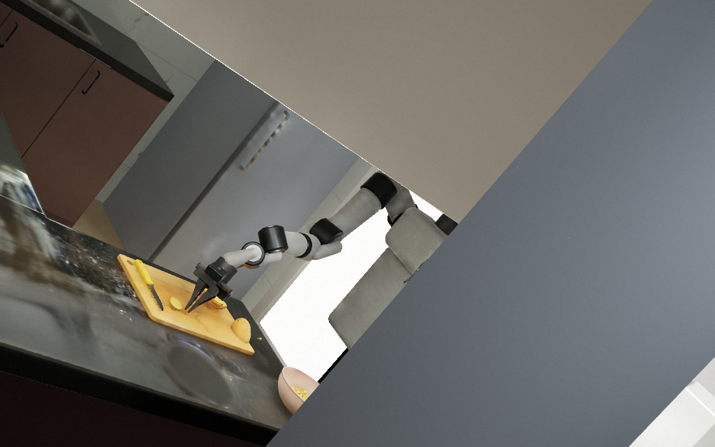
Q: distance between the knife at 137,262 and the light brown whole potato at 242,323? I need it in feet.
Answer:
1.0 feet
How far would I have to move to get from the spot at 376,290 to the spot at 271,383 in a straight line? I need it in feet.
Answer:
1.5 feet
Need to know the nearer one: the spot at 376,290 or the knife at 137,262.
Answer:
the knife at 137,262
